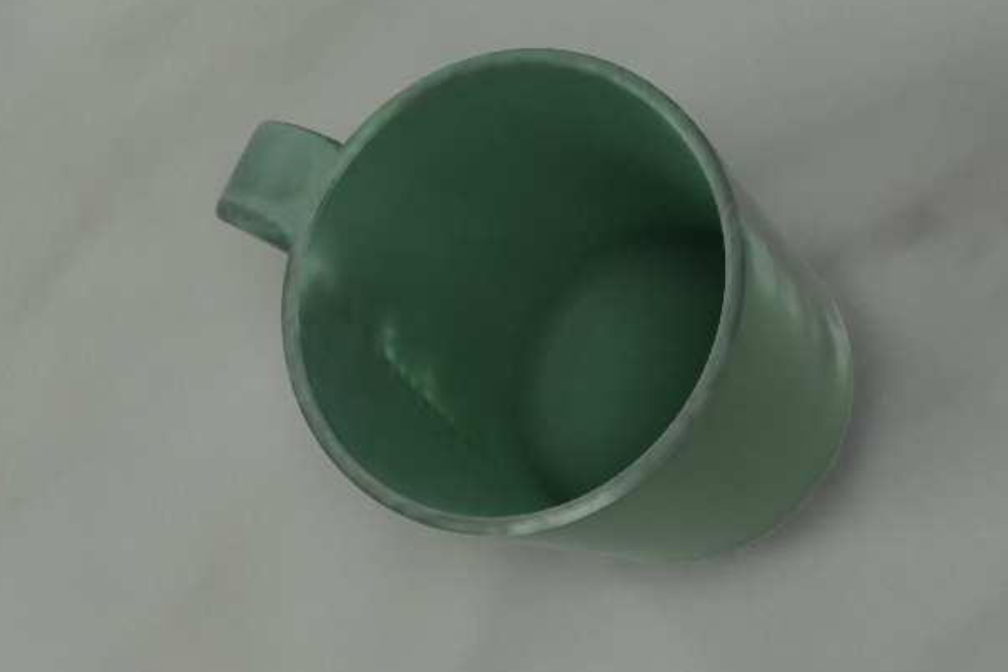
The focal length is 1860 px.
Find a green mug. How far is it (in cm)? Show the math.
Pixel: (454, 283)
Opposite edges: (443, 68), (656, 563)
Size in the image = √((656 - 443)² + (563 - 68)²) = 539 px
Actual size ≈ 10.8 cm
Distance from the camera = focal length × actual size / size in the image = 1860 × 10.8 / 539 = 37.3 cm
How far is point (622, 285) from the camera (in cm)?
43.2
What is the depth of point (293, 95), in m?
0.49
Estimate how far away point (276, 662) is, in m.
0.46
